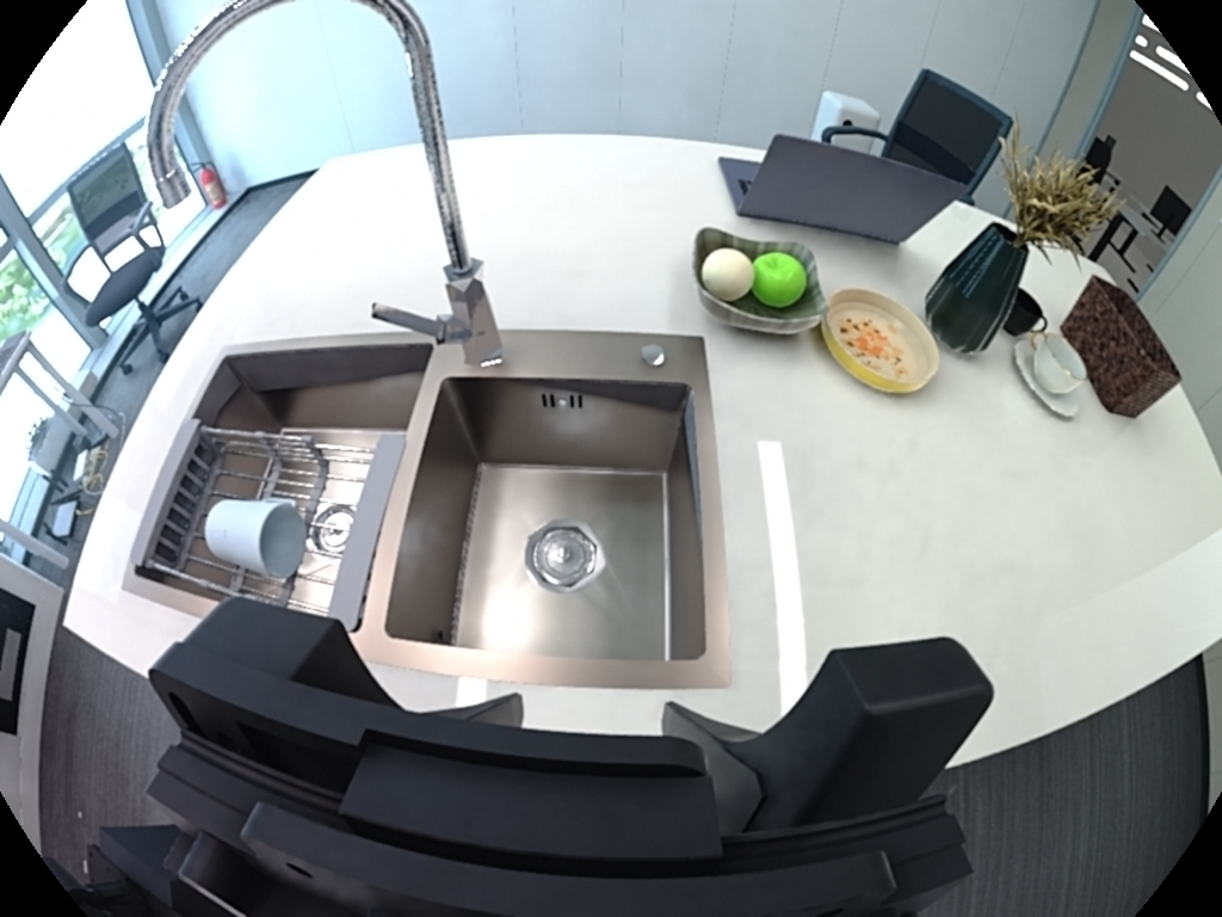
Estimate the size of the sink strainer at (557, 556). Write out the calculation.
Physical size ≈ 8.3 cm
Opposite edges: (533, 556), (593, 556)
Apparent size = 593 - 533 = 60 px
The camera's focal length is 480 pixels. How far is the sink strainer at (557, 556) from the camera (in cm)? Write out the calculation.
Depth = focal length × physical size / apparent size = 480 × 8.3 / 60 = 66.4 cm
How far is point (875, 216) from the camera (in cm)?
67.0
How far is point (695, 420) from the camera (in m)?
0.52
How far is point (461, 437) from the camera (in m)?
0.63
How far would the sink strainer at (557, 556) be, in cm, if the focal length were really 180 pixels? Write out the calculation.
Depth = focal length × physical size / apparent size = 180 × 8.3 / 60 = 24.9 cm
